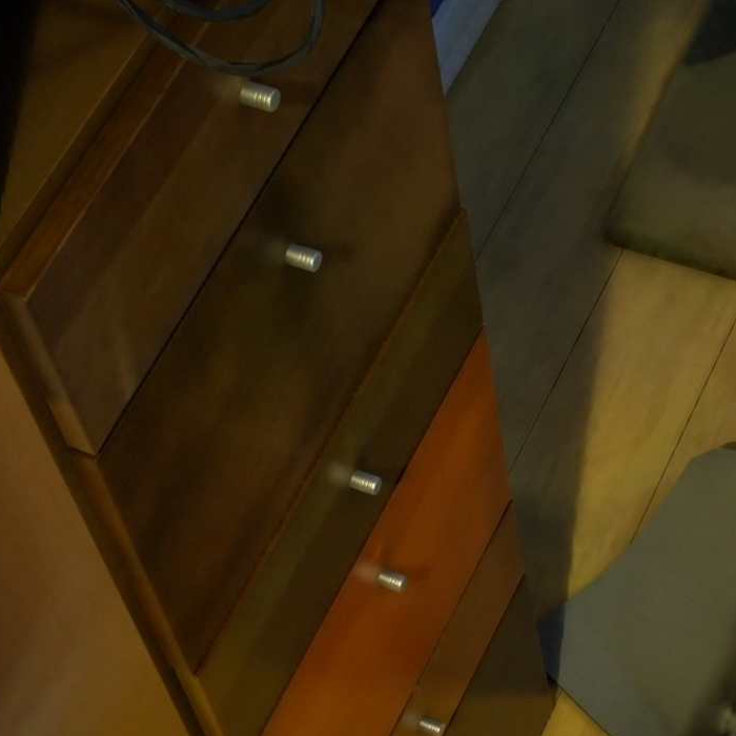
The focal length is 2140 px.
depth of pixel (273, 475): 1.19 m.
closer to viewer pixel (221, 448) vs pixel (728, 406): Pixel (221, 448).
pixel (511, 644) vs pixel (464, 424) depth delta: 0.28 m.
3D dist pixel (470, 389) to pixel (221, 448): 0.37 m.
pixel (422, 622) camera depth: 1.51 m.
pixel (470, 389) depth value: 1.45 m.
